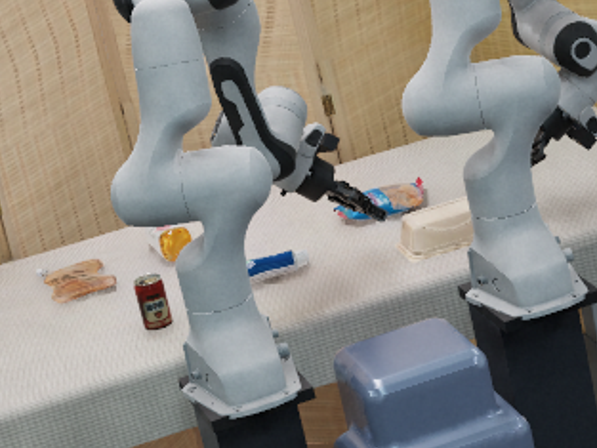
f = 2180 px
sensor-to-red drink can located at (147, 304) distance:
3.81 m
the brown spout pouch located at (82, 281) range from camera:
4.11 m
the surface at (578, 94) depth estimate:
3.88 m
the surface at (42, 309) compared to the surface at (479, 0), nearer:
The surface at (479, 0)
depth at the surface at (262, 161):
3.37 m
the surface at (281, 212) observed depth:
4.26 m
